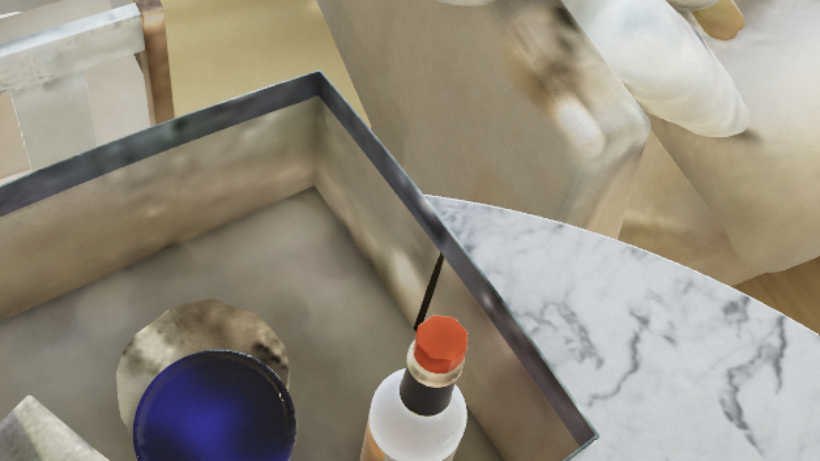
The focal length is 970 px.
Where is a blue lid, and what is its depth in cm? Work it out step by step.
Location: (188, 439)
Edge pixels: (133, 430), (297, 430)
Apparent size = 297 - 133 = 164 px
Actual size: about 8.7 cm
Depth = focal length * actual size / apparent size = 970 * 8.7 / 164 = 51.5 cm
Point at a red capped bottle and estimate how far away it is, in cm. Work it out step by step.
Location: (430, 412)
Edge pixels: (369, 414), (458, 444)
Apparent size = sqrt((458 - 369)^2 + (444 - 414)^2) = 94 px
Actual size: about 4.6 cm
Depth = focal length * actual size / apparent size = 970 * 4.6 / 94 = 47.5 cm
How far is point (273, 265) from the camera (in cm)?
63.5
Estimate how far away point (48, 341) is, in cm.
60.2
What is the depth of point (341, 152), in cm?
59.5
